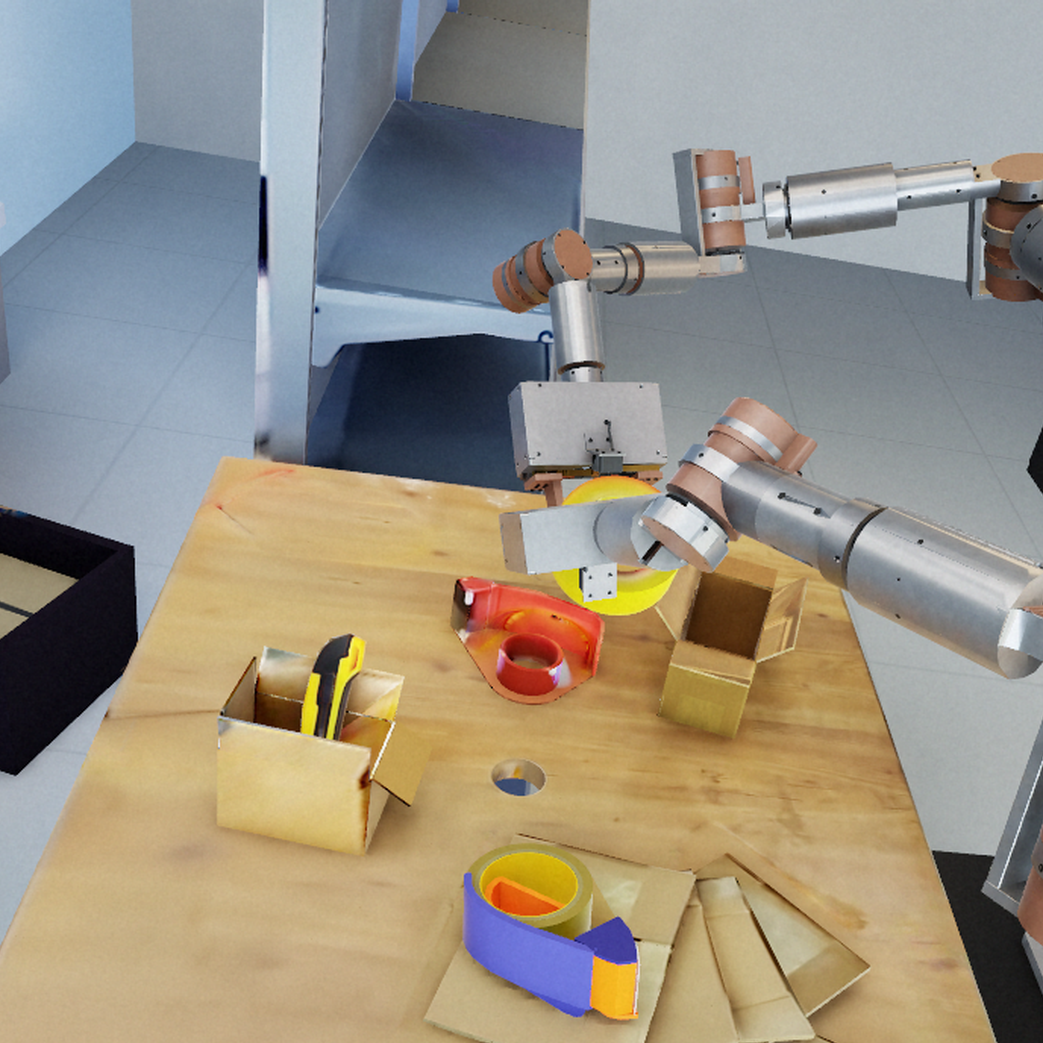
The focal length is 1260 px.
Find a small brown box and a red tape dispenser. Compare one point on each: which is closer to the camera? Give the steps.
Small brown box: pixel (255, 740), depth ≈ 101.4 cm
Red tape dispenser: pixel (549, 642), depth ≈ 131.8 cm
Compare the depths: 101.4 < 131.8
Answer: small brown box
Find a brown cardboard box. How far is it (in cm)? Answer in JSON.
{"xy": [739, 635], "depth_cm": 139.4}
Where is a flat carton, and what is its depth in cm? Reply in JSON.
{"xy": [695, 983], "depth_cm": 98.5}
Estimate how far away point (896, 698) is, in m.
2.77
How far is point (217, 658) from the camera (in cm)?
125.6
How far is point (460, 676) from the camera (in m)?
1.30
